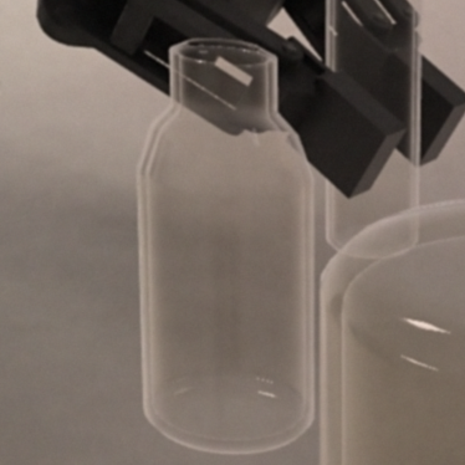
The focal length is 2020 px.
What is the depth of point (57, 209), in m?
0.499
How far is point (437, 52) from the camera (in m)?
0.639
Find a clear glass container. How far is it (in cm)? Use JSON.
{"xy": [248, 256], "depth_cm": 35.6}
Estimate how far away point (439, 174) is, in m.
0.523
